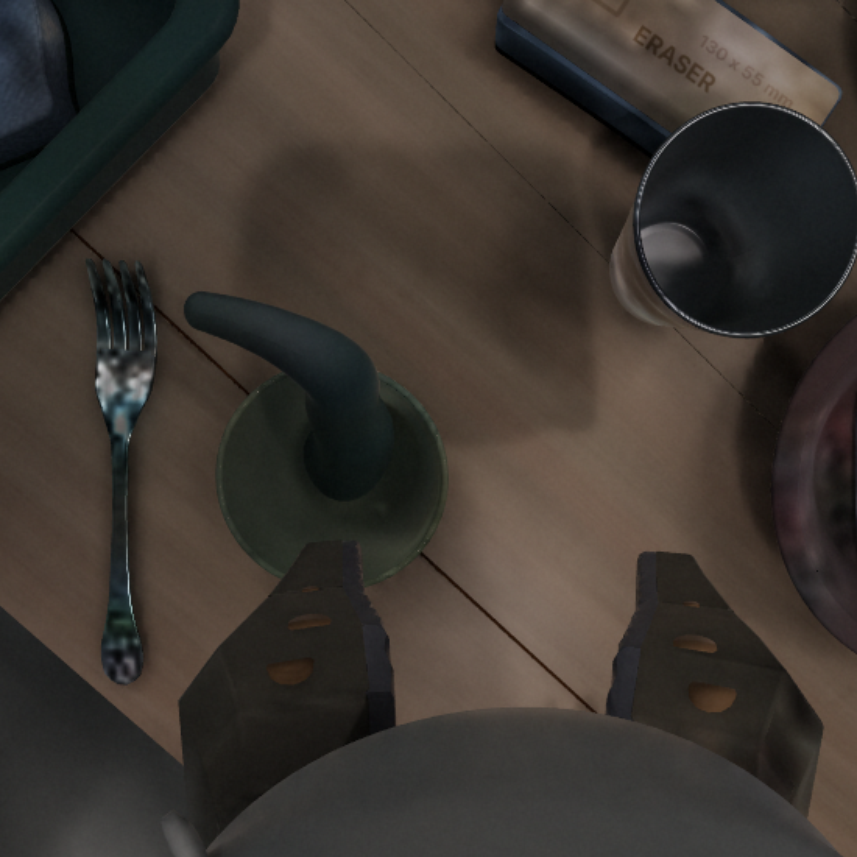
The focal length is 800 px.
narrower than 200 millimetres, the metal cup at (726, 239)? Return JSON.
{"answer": true}

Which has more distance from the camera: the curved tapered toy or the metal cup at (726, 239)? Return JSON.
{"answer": "metal cup"}

